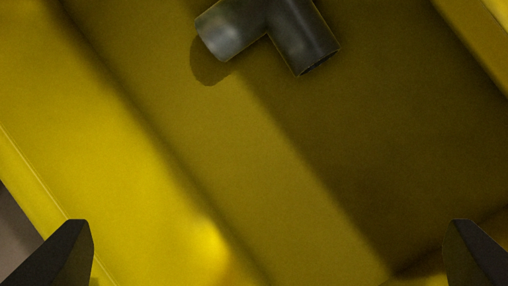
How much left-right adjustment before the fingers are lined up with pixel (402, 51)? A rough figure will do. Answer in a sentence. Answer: The horizontal offset in the image from the tool tip to pixel (402, 51) is 6 centimetres to the right.
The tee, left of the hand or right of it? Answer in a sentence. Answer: To reach the tee, the hand has to go right.
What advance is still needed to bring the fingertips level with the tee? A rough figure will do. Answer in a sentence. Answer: The fingertips would draw even with the tee after a forward move of 10 centimetres.
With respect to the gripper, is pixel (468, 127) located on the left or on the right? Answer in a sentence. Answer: From the hand's current position, pixel (468, 127) is to the right.
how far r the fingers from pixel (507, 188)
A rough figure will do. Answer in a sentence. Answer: From the end effector fingertips to pixel (507, 188) it is 13 centimetres.
